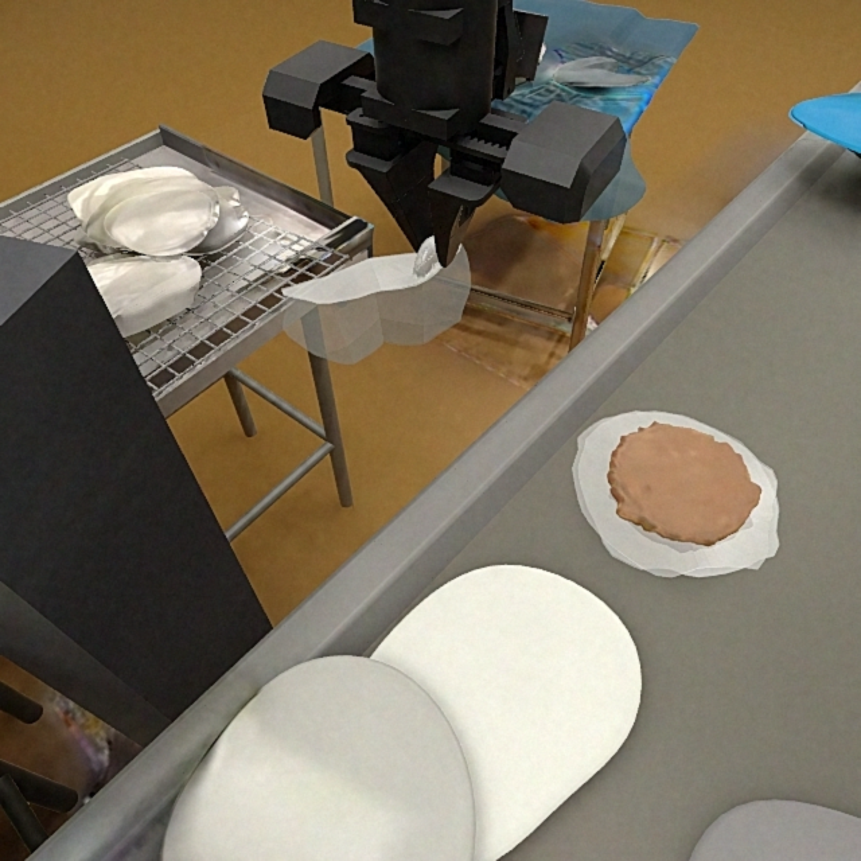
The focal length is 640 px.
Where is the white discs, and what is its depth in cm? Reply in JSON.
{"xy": [172, 234], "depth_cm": 72.1}
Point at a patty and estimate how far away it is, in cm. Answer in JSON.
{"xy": [658, 476], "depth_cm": 41.5}
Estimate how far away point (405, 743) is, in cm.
32.1
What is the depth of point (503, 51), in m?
0.309
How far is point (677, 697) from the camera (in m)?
0.357
